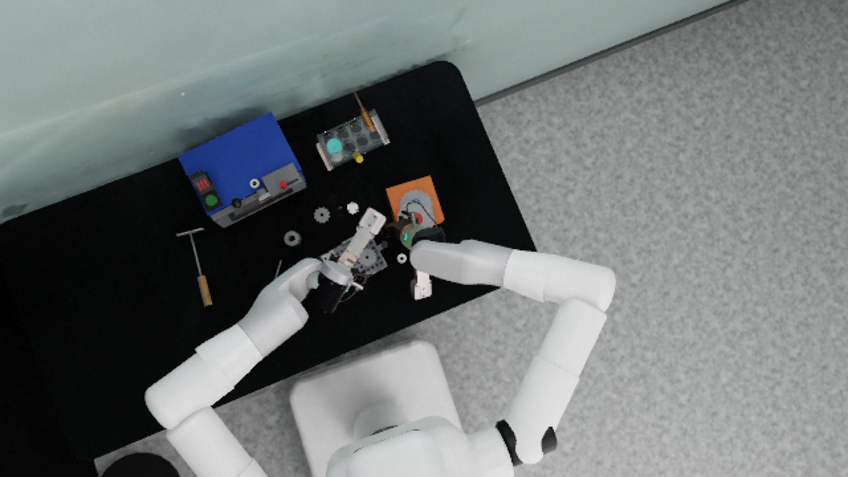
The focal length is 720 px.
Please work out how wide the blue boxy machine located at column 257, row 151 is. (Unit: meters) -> 0.23 meters
